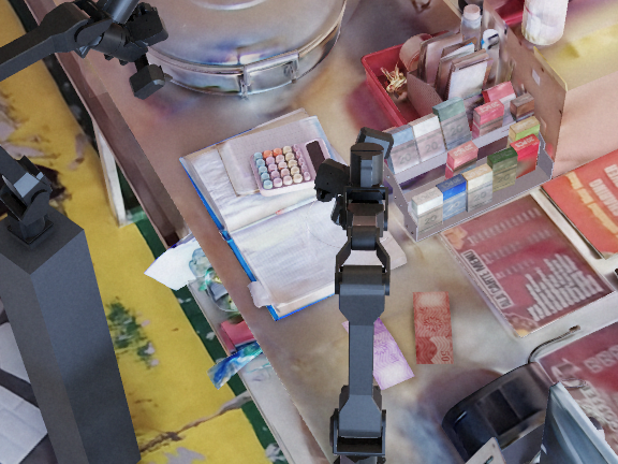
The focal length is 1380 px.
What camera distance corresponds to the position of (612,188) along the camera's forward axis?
2654 millimetres

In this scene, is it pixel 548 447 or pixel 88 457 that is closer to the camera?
pixel 548 447

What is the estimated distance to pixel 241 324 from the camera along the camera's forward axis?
2958 millimetres

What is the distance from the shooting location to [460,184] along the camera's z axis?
256.1cm

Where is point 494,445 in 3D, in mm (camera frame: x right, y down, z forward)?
(287, 331, 2143)

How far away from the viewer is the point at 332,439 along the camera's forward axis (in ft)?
7.288

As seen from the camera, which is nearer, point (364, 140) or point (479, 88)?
point (364, 140)

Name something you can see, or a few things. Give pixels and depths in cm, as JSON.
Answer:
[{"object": "small box", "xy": [452, 208], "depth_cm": 260.1}, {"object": "large silver pot", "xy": [234, 83], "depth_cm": 281.6}, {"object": "pink calculator", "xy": [287, 164], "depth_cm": 264.8}]

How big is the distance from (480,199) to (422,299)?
9.60 inches

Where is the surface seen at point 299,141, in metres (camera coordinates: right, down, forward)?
(-0.018, -0.178, 2.710)

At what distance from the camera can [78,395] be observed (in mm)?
2944

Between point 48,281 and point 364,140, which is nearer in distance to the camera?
point 364,140

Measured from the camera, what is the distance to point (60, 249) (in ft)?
8.571

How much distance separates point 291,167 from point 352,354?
1.996 feet

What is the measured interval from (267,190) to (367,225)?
49.6 cm

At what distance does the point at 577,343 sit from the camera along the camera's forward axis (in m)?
2.440

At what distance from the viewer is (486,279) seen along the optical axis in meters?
2.532

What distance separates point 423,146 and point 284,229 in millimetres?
303
